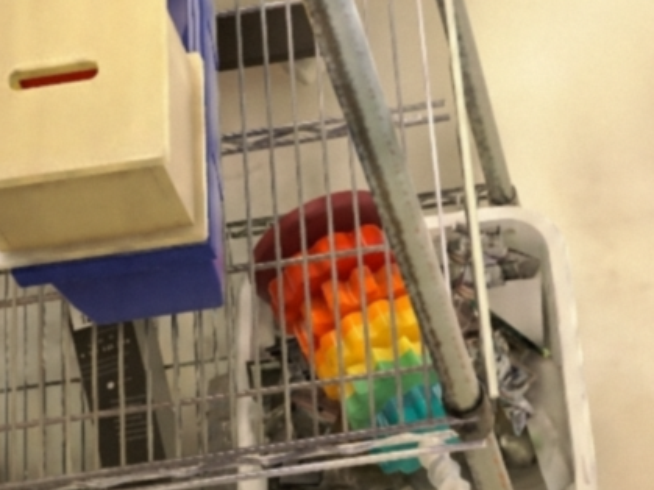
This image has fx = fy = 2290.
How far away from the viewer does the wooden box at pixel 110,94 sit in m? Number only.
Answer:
1.47
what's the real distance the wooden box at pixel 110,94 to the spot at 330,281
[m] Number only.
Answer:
0.62
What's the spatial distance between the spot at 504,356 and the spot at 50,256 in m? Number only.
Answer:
0.64
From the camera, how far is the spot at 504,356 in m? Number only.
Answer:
2.08
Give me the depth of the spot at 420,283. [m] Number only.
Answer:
1.41
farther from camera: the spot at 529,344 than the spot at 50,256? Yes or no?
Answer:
Yes
